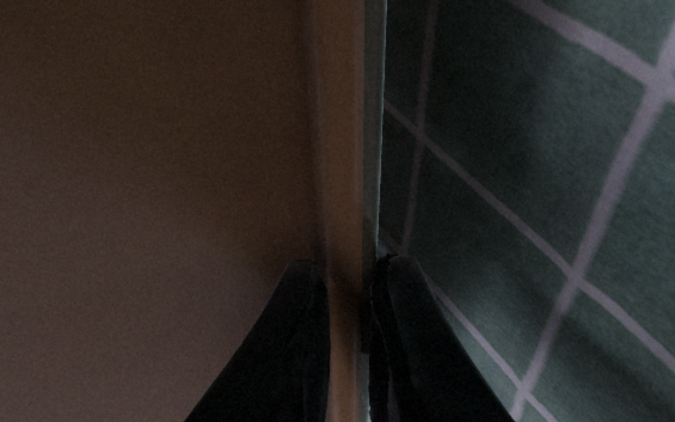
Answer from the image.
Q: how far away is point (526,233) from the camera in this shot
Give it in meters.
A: 0.109
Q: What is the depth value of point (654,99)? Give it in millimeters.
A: 74
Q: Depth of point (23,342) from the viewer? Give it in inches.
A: 3.3
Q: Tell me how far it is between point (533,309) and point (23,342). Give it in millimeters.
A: 89
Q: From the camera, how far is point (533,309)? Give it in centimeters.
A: 11.4
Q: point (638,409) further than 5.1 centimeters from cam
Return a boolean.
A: True
